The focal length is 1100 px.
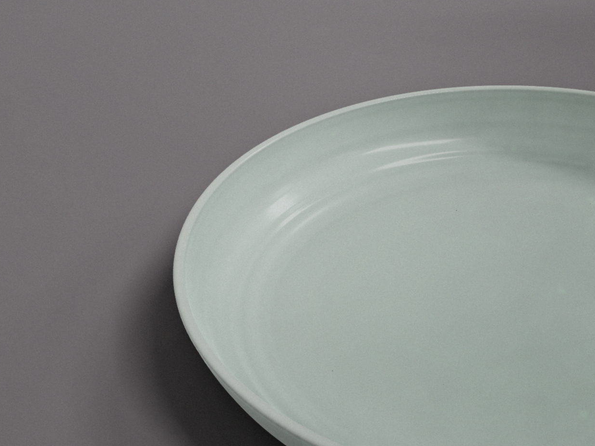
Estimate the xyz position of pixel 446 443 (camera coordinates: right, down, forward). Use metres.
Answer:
(0.038, 0.056, 0.278)

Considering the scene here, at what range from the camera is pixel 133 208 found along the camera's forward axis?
15.40 inches

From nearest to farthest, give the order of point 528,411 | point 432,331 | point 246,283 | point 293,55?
point 528,411 → point 432,331 → point 246,283 → point 293,55

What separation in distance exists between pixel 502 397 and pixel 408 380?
25 millimetres

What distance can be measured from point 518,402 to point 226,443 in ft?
0.254

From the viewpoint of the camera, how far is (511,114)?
39.4 cm

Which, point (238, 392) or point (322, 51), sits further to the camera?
point (322, 51)

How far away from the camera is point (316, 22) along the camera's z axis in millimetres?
524

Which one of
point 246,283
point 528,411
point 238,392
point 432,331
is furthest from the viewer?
point 246,283

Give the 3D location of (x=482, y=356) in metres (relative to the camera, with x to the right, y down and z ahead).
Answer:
(0.052, 0.037, 0.306)

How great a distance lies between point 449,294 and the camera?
1.085 feet

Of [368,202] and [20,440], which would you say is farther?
[368,202]

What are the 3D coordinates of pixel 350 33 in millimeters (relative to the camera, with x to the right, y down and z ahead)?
(25, -88, 511)

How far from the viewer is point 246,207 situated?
0.357 metres

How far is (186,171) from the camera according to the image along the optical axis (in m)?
0.411

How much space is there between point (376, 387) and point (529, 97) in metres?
0.143

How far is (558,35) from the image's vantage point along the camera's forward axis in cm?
49.6

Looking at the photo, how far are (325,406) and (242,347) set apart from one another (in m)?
0.032

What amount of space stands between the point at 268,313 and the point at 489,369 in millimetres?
68

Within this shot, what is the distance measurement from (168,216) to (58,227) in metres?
0.038

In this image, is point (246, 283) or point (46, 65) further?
point (46, 65)

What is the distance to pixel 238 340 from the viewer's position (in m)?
0.312

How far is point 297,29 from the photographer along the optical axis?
0.518 metres
